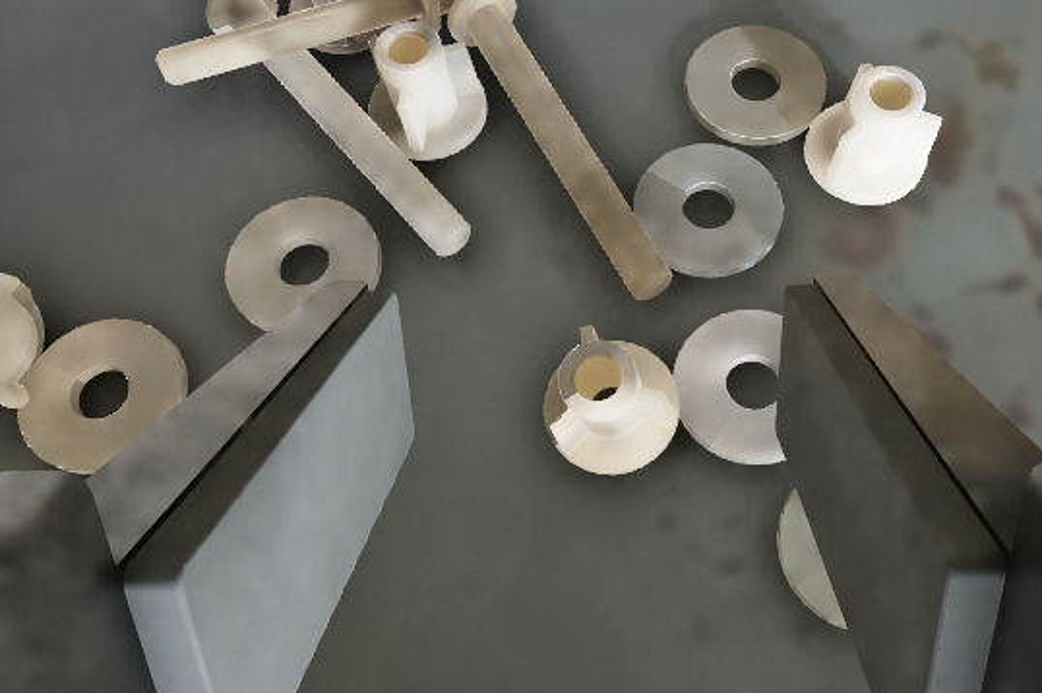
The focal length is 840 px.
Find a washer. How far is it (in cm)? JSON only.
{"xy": [314, 219], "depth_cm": 16.1}
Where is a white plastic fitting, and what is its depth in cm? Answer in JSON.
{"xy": [886, 126], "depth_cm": 15.0}
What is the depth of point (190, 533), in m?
0.047
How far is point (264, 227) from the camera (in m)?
0.161
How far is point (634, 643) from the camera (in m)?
0.136
